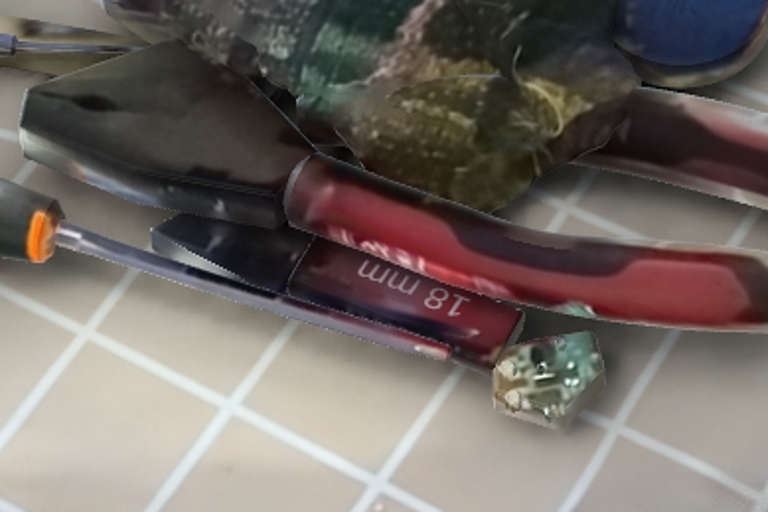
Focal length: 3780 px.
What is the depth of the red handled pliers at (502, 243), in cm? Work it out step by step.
True size ≈ 19.4 cm
Edges: (45, 81), (751, 331)
Size in the image = √((751 − 45)² + (331 − 81)²) = 749 px
Depth = focal length × true size / size in the image = 3780 × 19.4 / 749 = 97.9 cm
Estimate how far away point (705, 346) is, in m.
0.96
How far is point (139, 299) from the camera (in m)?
0.96
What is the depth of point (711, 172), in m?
0.96
